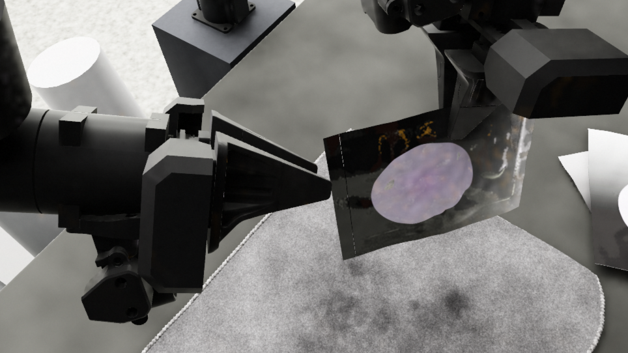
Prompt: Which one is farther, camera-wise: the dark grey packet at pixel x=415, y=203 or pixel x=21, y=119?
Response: dark grey packet at pixel x=415, y=203

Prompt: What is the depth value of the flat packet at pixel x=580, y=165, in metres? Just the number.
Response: 0.531

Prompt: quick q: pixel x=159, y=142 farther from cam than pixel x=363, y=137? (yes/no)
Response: no

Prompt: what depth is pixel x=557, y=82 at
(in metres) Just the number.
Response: 0.231

